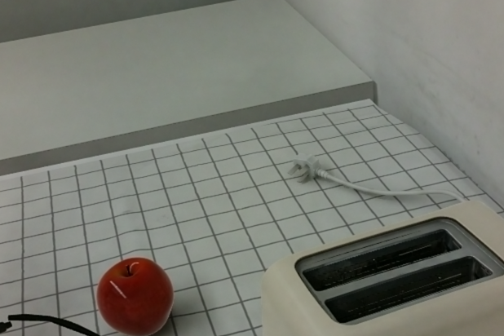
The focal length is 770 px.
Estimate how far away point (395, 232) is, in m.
0.636
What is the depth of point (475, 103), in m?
0.967
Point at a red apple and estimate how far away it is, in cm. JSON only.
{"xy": [129, 297], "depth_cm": 76.2}
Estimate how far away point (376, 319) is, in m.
0.543
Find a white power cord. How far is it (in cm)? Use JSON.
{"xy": [308, 162], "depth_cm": 102.8}
